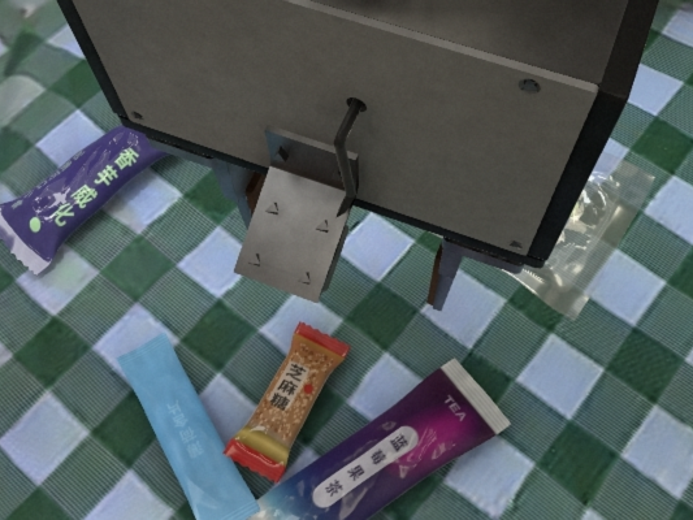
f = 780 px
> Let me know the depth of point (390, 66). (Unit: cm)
17.2 centimeters
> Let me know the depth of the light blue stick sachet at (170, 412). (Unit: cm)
35.0 centimeters
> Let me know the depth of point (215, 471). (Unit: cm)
33.6 centimeters
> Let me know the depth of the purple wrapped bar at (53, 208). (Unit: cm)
38.9 centimeters
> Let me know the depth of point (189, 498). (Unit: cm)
33.0 centimeters
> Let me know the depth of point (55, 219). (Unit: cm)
38.6 centimeters
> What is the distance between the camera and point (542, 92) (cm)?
16.0 centimeters
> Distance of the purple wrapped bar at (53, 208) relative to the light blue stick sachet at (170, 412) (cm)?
12.2 centimeters
